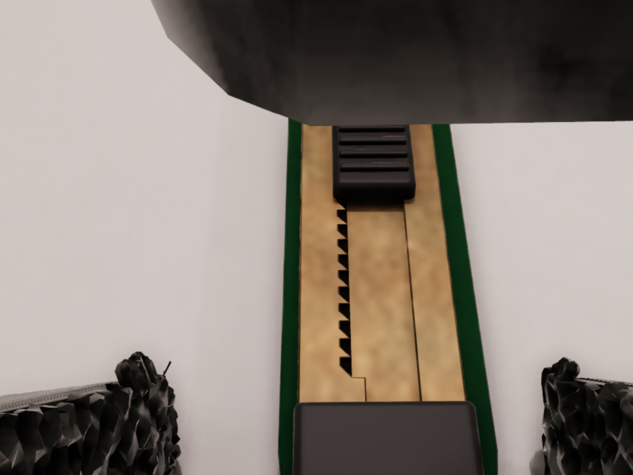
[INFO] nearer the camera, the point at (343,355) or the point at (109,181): point at (343,355)
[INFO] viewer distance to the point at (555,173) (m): 0.158
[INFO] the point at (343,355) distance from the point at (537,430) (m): 0.030
